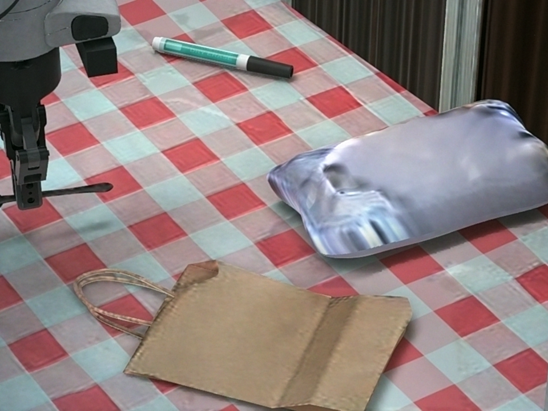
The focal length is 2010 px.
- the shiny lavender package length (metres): 0.24
